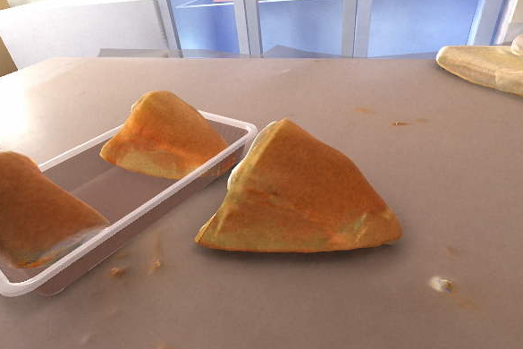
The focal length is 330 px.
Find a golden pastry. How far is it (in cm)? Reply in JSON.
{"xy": [172, 153], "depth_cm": 26.8}
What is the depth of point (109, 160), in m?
0.303
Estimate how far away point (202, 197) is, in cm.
26.6
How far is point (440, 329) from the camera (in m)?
0.159
